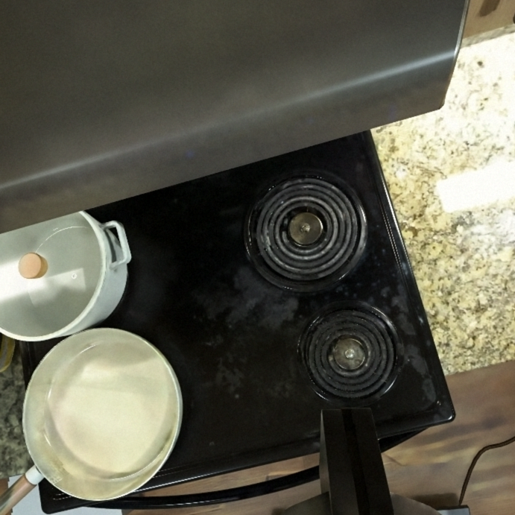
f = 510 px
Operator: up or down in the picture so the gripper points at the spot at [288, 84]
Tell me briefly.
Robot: Up from the camera's view.
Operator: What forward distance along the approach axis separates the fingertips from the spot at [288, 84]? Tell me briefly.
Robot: Approx. 60 mm.
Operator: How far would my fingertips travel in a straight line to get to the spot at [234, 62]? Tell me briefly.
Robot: 110 mm from the fingertips.
